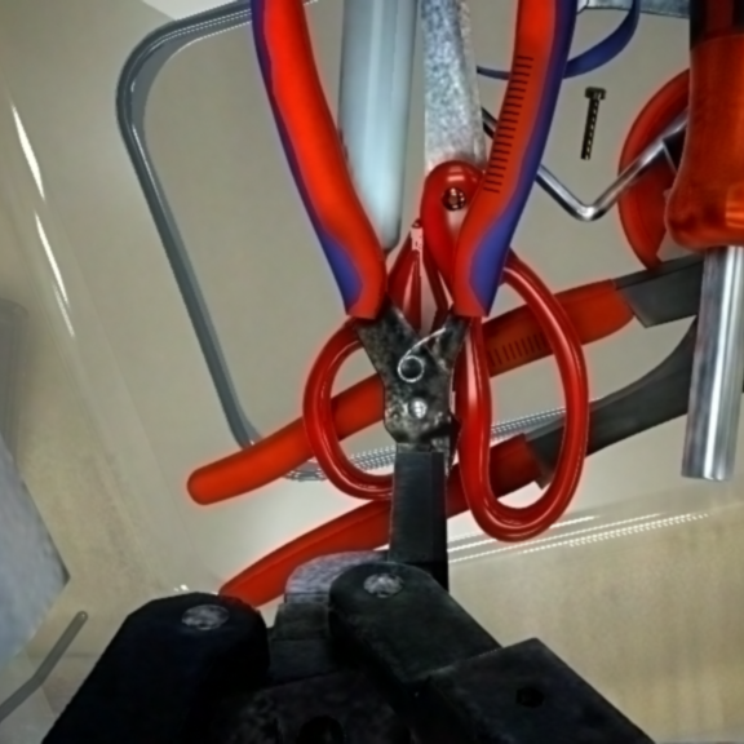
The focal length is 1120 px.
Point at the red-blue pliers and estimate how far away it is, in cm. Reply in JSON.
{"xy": [421, 394], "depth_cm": 26.9}
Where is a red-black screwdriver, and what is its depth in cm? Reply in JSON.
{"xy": [726, 202], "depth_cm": 22.8}
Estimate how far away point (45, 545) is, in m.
0.262
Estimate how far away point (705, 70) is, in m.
0.237
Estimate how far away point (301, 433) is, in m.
0.298
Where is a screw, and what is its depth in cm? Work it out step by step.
Location: (592, 93)
Endpoints: (582, 158), (596, 86)
Span in pixels = √((596 − 582)² + (158 − 86)²) = 73 px
True span ≈ 1.8 cm
Depth = focal length × true span ÷ span in pixels = 1120 × 1.8 ÷ 73 = 27.6 cm
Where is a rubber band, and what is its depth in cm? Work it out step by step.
Location: (615, 47)
Endpoints: (572, 77), (639, 14)
Span in pixels = √((639 − 572)² + (77 − 14)²) = 92 px
True span ≈ 2.1 cm
Depth = focal length × true span ÷ span in pixels = 1120 × 2.1 ÷ 92 = 25.6 cm
